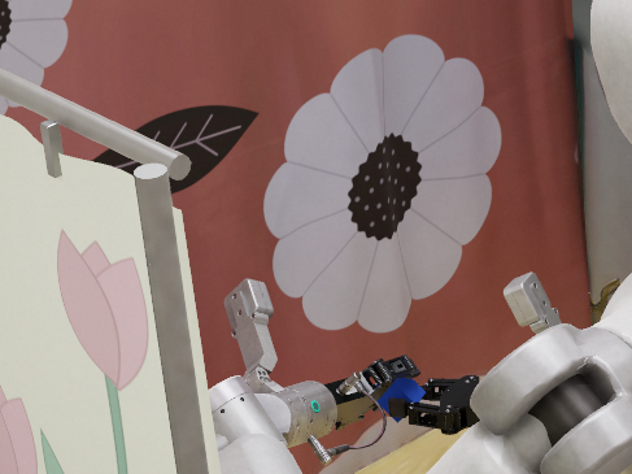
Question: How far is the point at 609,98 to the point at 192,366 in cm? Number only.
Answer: 57

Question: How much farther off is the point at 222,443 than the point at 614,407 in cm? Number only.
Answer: 42

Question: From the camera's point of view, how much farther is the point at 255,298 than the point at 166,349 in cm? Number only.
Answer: 91

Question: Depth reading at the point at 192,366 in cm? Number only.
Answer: 186

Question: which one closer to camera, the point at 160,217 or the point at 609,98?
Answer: point at 160,217

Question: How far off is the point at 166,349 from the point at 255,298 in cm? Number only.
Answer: 91

